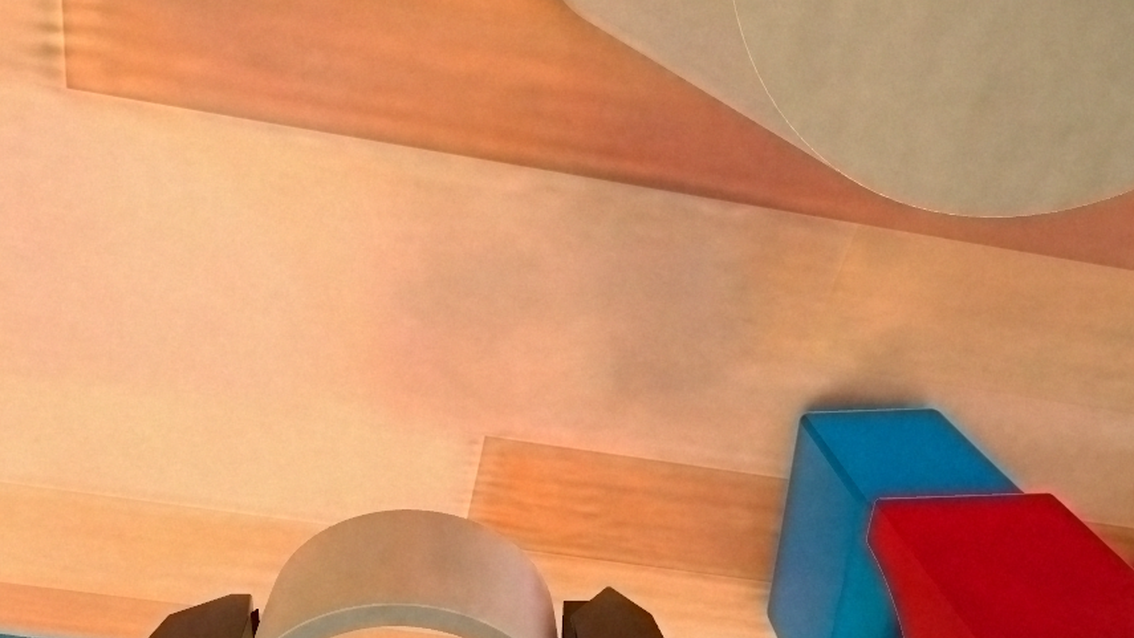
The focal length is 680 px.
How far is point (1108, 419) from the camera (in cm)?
14.5
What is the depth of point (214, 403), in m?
0.14
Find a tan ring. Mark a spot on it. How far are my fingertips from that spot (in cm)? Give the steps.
Where the fingertips would meet: pixel (411, 632), depth ≈ 9.7 cm
Tan ring: pixel (415, 559), depth ≈ 8.3 cm
Ahead = object depth - fingertip depth = 8.3 - 9.7 = -1.4 cm
Right of the fingertips ≈ 0.2 cm
Down from the fingertips ≈ -1.7 cm
Straight-line distance = sqrt(ahead^2 + right^2 + down^2) = sqrt((-1.4)^2 + 0.2^2 + (-1.7)^2) = 2.2 cm
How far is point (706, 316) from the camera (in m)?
0.14
